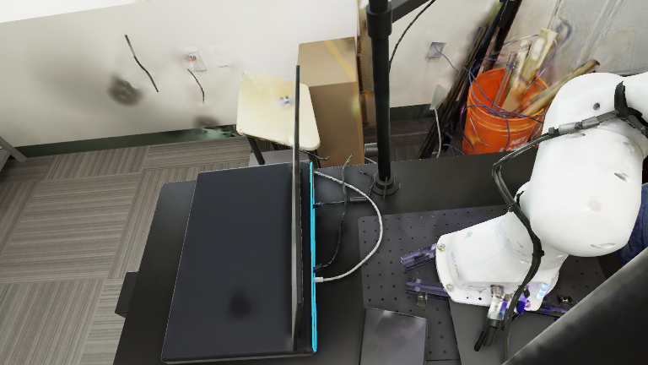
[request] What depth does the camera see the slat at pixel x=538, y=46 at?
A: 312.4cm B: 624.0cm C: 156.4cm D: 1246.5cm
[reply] C
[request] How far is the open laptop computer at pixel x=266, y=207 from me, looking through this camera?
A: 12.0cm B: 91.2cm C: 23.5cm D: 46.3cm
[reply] B
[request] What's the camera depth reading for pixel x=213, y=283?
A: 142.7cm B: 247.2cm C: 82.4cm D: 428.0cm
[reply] C
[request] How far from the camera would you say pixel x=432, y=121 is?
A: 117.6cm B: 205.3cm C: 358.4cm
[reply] B
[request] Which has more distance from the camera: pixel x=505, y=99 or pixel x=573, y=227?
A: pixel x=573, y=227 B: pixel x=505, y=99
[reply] B
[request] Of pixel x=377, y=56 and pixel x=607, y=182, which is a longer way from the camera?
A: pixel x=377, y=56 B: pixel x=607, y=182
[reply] A
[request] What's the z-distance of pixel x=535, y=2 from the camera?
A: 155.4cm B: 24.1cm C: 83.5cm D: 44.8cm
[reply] A
